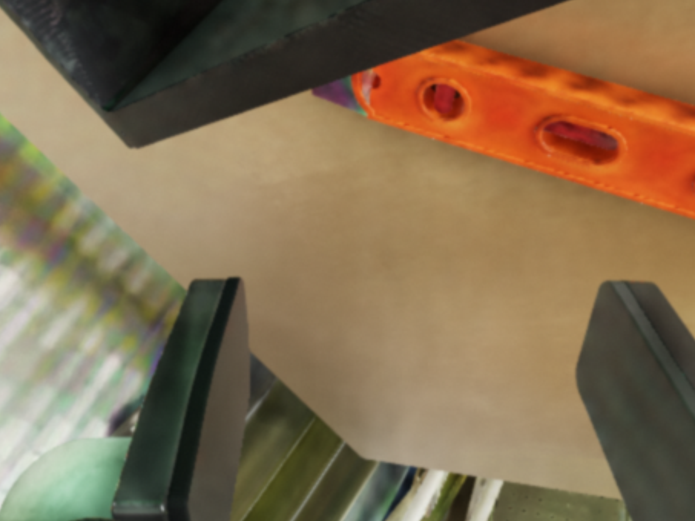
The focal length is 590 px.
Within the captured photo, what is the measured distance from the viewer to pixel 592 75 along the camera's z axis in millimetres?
224

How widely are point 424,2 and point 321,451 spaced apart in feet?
2.467

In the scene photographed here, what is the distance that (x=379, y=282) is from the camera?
39.2cm

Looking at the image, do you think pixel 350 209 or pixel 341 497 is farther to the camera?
pixel 341 497

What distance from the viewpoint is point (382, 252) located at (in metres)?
0.365

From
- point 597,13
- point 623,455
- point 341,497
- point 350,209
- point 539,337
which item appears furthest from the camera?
point 341,497

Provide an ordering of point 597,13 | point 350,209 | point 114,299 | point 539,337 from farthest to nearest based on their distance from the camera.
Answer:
point 114,299 → point 539,337 → point 350,209 → point 597,13

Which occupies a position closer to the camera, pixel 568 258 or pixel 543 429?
pixel 568 258

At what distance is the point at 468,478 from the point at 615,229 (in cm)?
134.8

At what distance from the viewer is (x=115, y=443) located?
6.4cm

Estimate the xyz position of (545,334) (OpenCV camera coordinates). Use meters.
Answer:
(0.123, 0.046, 0.367)

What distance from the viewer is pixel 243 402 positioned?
86 mm

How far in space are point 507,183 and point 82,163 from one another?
301 millimetres

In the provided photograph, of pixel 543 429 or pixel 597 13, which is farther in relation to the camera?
pixel 543 429

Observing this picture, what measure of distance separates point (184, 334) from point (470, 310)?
0.322 meters

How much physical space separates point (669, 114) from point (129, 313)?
656 millimetres

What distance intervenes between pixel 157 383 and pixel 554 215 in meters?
0.257

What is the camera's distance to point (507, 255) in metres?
0.324

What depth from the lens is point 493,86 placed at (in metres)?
0.227

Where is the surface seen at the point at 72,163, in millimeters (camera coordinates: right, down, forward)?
(-198, -71, 423)

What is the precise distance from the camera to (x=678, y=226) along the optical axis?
0.265 m

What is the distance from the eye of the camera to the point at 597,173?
0.240 metres

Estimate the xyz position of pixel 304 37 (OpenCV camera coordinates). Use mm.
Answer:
(-7, -37, 96)
